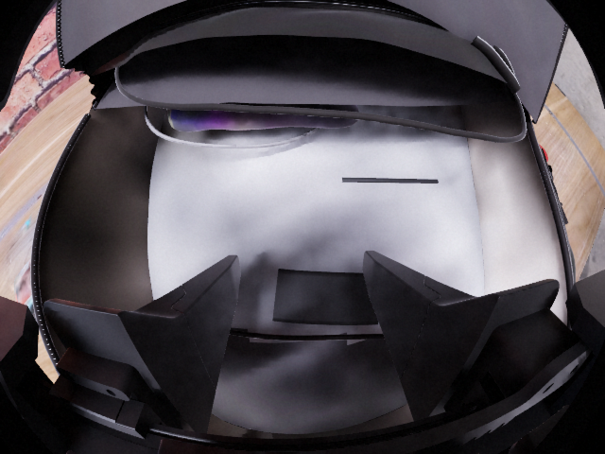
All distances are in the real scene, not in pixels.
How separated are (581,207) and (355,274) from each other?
16.47 inches

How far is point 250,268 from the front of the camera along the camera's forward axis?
146 millimetres

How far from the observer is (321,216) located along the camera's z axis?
0.511 feet

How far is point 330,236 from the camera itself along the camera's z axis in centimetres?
15.1

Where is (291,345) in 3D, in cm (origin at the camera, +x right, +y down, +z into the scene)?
(-0.6, 6.5, 13.0)

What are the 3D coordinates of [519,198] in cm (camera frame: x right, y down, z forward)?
(15.3, -2.0, 13.3)

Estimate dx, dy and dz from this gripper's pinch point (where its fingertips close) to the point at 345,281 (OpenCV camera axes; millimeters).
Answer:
(24, 14, 28)

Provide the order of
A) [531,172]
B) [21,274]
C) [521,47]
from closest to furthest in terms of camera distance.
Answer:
[521,47]
[531,172]
[21,274]

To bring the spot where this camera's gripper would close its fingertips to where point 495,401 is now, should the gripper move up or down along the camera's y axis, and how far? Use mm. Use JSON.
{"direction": "down", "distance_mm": 20}

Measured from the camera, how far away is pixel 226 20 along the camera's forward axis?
0.267 ft

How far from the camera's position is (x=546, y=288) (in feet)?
0.128

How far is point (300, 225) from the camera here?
0.153 m

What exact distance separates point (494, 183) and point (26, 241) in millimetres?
528

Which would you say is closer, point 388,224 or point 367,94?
point 367,94

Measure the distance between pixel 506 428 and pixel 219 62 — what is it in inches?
7.57

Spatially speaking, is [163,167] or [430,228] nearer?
[430,228]

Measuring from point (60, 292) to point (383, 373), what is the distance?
7.53 inches

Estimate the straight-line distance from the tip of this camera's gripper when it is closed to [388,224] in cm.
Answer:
7.2

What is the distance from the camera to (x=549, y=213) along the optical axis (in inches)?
4.10

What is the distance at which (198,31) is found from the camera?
0.083 metres

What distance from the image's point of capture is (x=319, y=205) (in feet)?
0.518

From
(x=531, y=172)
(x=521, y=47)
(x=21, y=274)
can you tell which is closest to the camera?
(x=521, y=47)

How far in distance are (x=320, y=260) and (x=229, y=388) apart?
97mm

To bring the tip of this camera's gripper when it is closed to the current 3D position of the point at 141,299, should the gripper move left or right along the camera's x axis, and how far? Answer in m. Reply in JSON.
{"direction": "left", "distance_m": 0.107}

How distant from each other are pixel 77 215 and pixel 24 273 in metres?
0.204

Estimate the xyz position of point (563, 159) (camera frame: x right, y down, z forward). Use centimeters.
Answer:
(43.7, -11.3, 25.2)

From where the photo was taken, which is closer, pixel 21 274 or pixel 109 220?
pixel 109 220
